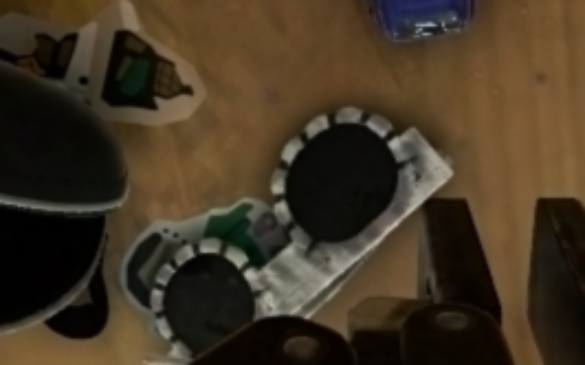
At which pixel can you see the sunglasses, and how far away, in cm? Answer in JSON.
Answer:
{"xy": [313, 187], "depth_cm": 33.4}

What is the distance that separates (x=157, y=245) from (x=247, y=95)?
6.2 cm

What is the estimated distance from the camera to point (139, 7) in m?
0.328

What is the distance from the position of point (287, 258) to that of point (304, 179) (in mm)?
26

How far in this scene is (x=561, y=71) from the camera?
0.329m

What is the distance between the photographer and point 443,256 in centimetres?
14.4

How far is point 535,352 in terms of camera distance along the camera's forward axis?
37.0 cm

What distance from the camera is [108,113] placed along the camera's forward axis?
13.46 inches

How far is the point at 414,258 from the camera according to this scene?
0.357m

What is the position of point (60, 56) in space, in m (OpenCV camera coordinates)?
(-0.073, -0.039, 0.335)

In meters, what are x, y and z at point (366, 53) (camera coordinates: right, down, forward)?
(0.023, -0.040, 0.330)

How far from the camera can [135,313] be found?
37.1 cm

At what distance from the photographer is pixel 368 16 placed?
32.5cm
